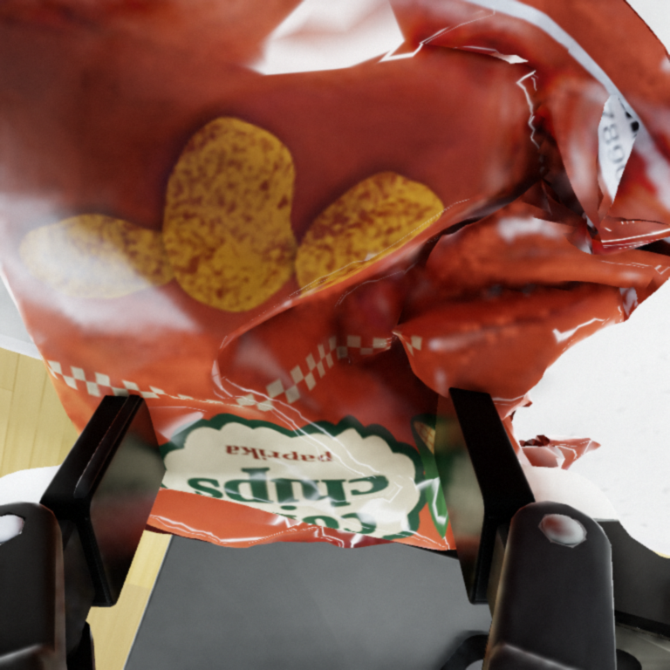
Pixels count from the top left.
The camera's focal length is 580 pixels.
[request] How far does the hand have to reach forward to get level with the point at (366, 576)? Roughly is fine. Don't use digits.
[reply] eight centimetres
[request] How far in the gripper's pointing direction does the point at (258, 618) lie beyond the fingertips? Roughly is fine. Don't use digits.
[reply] nine centimetres
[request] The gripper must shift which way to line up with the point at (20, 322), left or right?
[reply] left
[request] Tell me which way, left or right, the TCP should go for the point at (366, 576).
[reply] right
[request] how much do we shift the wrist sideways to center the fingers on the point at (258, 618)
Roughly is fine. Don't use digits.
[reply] left: three centimetres
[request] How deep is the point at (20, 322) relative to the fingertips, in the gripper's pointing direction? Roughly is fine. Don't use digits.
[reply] three centimetres
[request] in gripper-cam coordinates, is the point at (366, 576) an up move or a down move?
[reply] down
